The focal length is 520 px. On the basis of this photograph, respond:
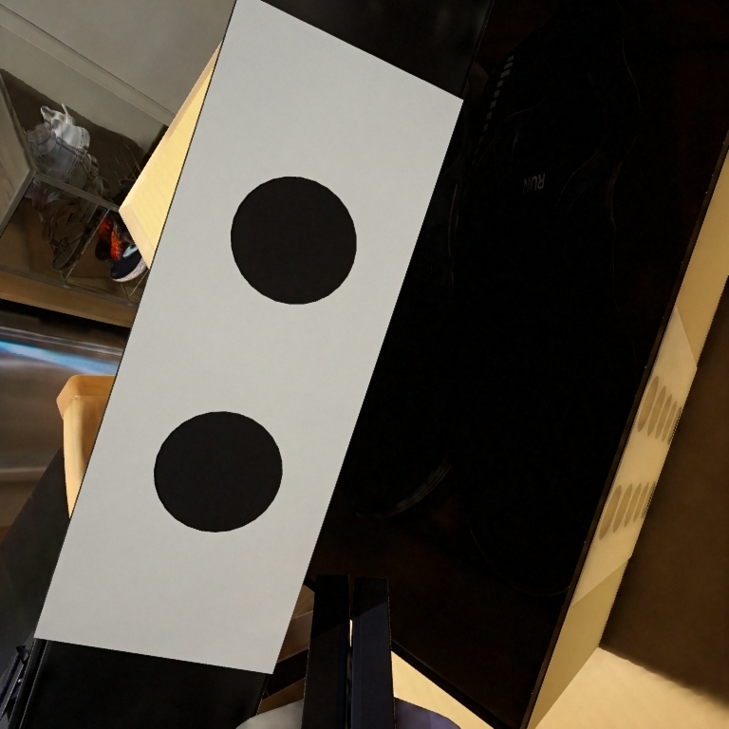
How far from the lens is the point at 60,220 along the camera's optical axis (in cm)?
153.4

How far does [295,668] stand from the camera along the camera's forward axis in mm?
672

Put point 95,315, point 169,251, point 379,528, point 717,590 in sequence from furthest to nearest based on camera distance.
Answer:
point 95,315
point 379,528
point 717,590
point 169,251

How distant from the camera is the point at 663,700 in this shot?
0.25 m

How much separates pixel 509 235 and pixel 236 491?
8.19 inches

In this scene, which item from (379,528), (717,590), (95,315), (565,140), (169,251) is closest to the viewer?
(169,251)

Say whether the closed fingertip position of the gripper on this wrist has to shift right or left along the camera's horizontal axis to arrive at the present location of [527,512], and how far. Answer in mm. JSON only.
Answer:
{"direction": "right", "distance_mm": 81}

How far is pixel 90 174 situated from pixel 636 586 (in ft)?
5.40

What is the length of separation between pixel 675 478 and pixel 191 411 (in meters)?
0.26

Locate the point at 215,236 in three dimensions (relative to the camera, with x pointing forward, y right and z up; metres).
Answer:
(0.079, -0.023, 0.020)

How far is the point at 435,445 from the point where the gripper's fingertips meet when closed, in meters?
0.19

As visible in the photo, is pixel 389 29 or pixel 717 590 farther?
pixel 717 590

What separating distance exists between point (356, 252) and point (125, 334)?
1702 mm

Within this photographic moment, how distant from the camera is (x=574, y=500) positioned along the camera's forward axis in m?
0.24

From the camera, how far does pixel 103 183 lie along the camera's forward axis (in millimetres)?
1404

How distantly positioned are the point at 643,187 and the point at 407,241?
26.4cm

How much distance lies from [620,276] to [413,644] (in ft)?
0.72

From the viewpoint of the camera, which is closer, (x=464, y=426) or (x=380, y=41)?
(x=380, y=41)

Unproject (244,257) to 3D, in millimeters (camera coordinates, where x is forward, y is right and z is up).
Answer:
(81, -19, 17)

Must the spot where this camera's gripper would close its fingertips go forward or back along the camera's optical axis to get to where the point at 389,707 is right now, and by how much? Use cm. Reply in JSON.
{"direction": "back", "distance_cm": 2.9}

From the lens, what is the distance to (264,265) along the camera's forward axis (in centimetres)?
8.1

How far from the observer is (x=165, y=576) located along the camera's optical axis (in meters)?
0.08

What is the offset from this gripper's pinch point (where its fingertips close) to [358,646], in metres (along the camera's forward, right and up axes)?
(-0.019, 0.002, 0.003)

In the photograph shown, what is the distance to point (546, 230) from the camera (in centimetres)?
24.1

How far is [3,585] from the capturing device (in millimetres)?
634

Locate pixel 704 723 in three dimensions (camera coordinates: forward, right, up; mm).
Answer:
(238, 157, -166)

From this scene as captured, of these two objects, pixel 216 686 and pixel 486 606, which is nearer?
pixel 216 686
